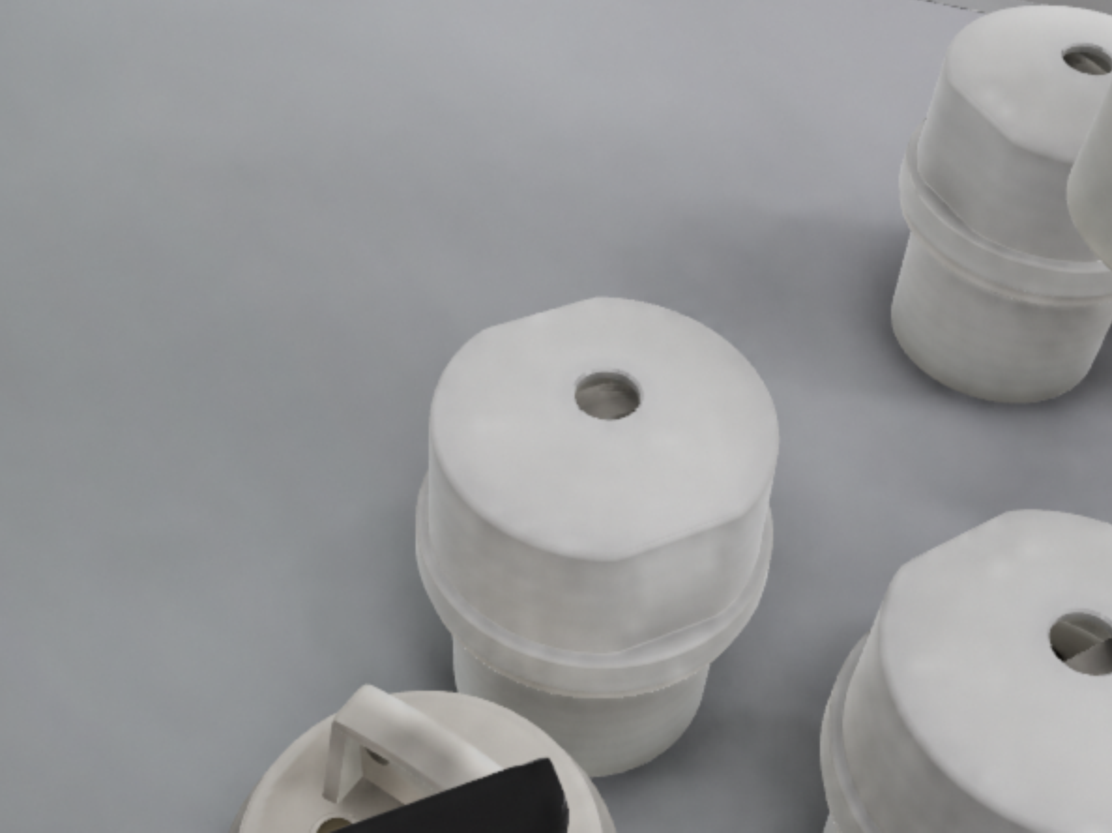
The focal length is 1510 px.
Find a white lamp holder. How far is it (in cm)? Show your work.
Location: (654, 558)
Edge pixels: (584, 690), (608, 297)
Size in the image = √((608 − 584)² + (690 − 297)²) = 394 px
True size ≈ 5.3 cm
Depth = focal length × true size / size in the image = 1510 × 5.3 / 394 = 20.3 cm
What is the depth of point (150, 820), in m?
0.22
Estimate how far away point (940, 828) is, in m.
0.17
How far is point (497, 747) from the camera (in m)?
0.18
